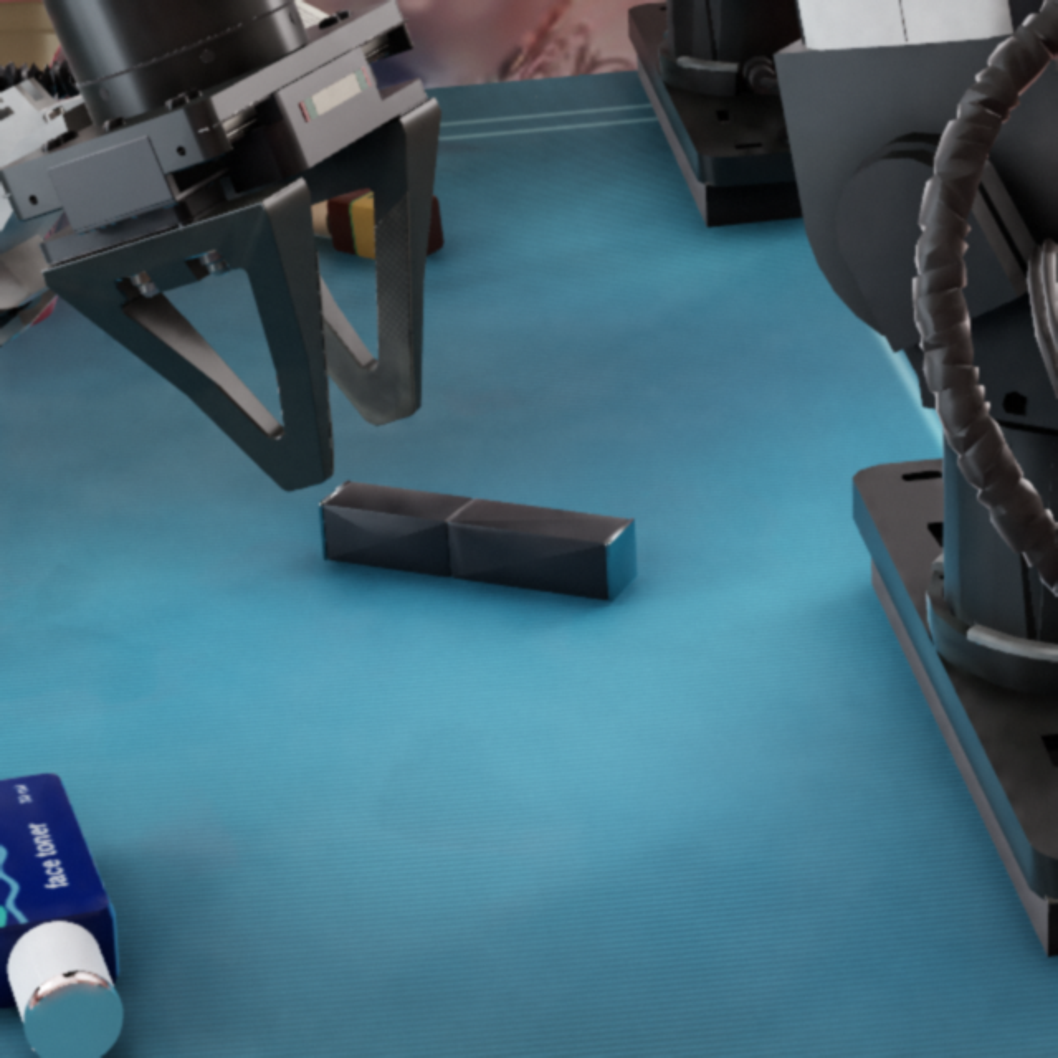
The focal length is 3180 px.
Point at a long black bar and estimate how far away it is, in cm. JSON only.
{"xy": [564, 556], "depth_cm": 79.2}
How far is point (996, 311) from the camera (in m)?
0.637
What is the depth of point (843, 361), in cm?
93.2
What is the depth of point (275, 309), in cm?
75.3
